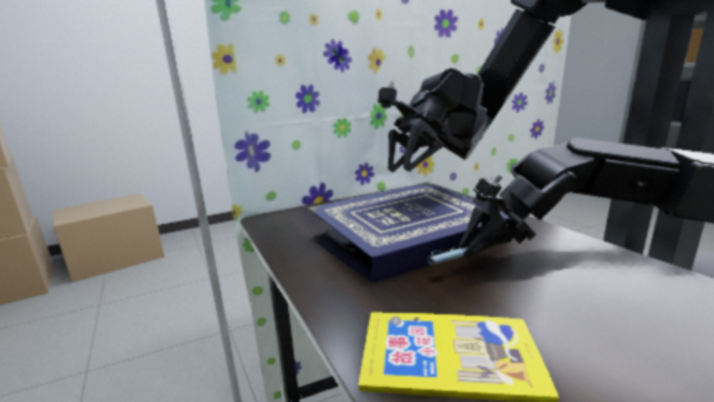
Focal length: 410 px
From where this photo was taken, how far away is the spot at x=201, y=390? Reply in plain English.
Answer:
The spot at x=201, y=390 sits about 1.43 metres away.
The spot at x=32, y=388 — depth? Reply in plain English.
Answer:
Depth: 1.44 metres.
For this image, determine the depth of the yellow paperback book at pixel x=454, y=352. Reply in plain English.
Answer:
Estimated at 0.49 metres.
What is the true 3D distance from the yellow paperback book at pixel x=454, y=352 to the spot at x=155, y=379? Reply in plain English.
Answer:
Around 1.46 metres, point to point.
